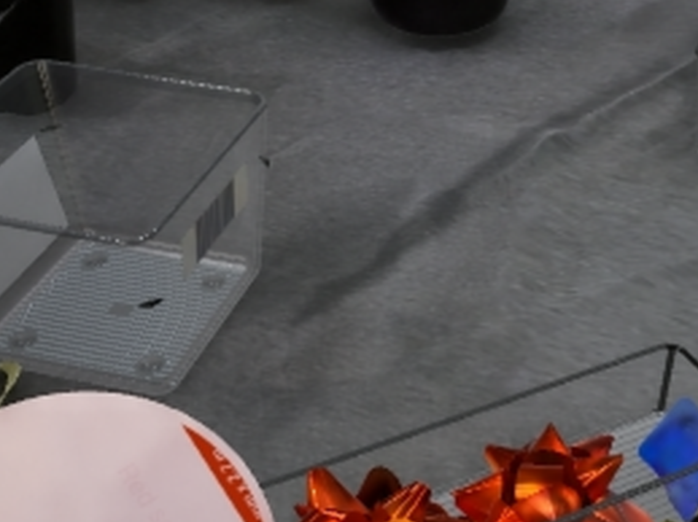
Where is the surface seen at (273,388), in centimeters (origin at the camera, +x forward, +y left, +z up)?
(43.5, 2.6, -4.6)

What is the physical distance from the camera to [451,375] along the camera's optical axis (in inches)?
17.07

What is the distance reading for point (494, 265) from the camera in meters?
0.483

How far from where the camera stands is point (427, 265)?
0.488 m

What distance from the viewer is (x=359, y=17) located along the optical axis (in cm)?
68.0

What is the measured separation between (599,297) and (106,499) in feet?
0.724

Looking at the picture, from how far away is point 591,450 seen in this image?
0.358 m

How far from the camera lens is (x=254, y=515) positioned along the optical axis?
0.319m

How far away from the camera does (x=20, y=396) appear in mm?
442

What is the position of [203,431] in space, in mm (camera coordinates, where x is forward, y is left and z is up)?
(329, 38, -46)

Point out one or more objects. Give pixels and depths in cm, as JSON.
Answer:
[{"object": "empty square clear container", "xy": [68, 232], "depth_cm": 38.3}]

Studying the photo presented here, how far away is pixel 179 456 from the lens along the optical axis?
0.325m
